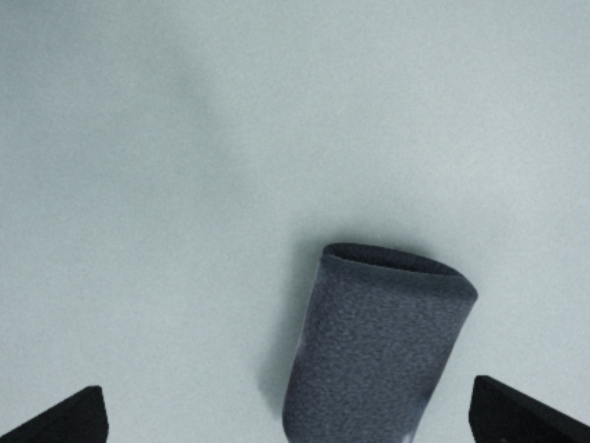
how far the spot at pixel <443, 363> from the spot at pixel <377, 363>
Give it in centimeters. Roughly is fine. My estimate is 4 centimetres.
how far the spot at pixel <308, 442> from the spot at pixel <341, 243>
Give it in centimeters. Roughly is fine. My estimate is 11 centimetres.
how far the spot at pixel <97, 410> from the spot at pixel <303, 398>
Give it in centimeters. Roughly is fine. My estimate is 15 centimetres.
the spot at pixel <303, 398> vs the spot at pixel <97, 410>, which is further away The spot at pixel <303, 398> is further away.
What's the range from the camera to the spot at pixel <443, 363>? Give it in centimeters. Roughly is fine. Around 23 centimetres.
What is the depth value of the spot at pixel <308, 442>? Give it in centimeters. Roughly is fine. Close to 23 centimetres.
